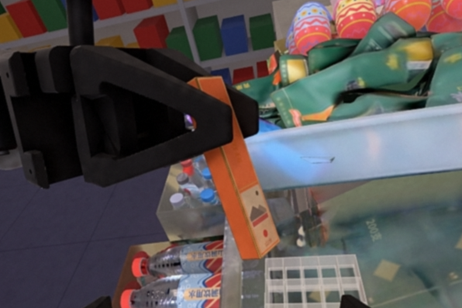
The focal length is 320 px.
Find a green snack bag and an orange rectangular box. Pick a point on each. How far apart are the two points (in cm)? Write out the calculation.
Green snack bag: at (318, 92), depth ≈ 27.4 cm
Orange rectangular box: at (239, 185), depth ≈ 13.4 cm
Gap in the image plane ≈ 10.2 cm
Depth gap = 27.4 − 13.4 = 14.0 cm
Total distance = √(gap in the image plane² + depth gap²) = √(10.2² + 14.0²) = 17.3 cm
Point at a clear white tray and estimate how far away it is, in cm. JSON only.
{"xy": [329, 262], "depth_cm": 25.4}
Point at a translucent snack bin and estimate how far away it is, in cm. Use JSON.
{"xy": [457, 126], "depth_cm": 27.3}
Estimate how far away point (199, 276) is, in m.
0.472
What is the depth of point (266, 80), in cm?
34.1
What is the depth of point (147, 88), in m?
0.134
